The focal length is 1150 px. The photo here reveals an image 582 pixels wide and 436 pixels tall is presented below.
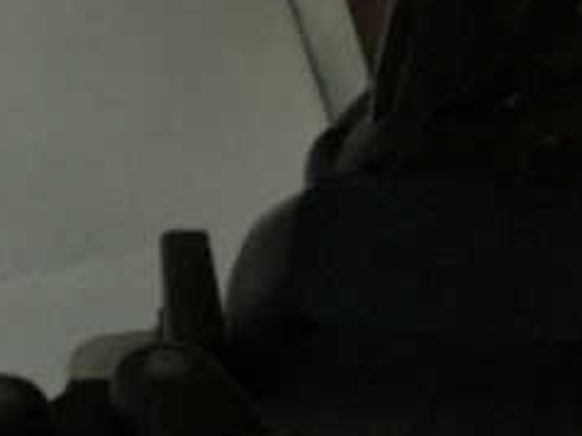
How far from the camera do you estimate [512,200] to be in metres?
0.132

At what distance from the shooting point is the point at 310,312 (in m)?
0.122

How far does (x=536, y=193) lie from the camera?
13.3 cm

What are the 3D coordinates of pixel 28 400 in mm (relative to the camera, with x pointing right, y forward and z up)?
(-27, 116, -19)

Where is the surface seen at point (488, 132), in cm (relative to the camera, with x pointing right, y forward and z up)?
(7.6, 45.6, 3.4)

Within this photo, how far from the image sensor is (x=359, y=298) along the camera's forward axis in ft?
0.406

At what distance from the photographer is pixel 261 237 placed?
0.435ft

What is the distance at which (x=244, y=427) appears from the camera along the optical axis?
0.113m

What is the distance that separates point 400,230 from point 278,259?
0.045 ft

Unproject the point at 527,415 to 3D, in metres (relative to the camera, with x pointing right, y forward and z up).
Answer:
(0.026, 0.135, -0.022)

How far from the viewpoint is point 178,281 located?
14.8cm

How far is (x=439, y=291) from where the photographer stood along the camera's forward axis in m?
0.126

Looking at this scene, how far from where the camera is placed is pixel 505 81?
443 millimetres
